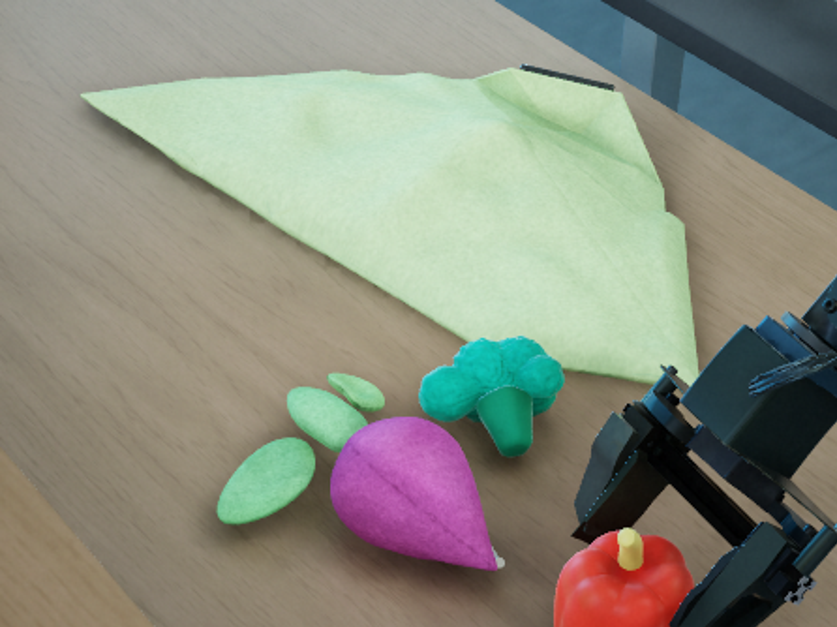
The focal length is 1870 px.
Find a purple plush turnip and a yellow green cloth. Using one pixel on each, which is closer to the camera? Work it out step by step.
Purple plush turnip: pixel (376, 496), depth ≈ 70.5 cm
Yellow green cloth: pixel (490, 199), depth ≈ 86.6 cm
Depths: 70.5 < 86.6
Closer to the camera: purple plush turnip
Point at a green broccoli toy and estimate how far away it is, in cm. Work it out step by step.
Position in the image: (486, 368)
Edges: (454, 363), (544, 411)
Size in pixels = √((544 − 454)² + (411 − 363)²) = 102 px
Actual size ≈ 4.2 cm
Distance from the camera = focal length × actual size ÷ size in pixels = 1870 × 4.2 ÷ 102 = 77.0 cm
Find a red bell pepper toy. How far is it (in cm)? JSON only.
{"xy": [625, 571], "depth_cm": 66.2}
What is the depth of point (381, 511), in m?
0.706
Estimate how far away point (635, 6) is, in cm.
115.3
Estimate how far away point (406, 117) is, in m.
0.915
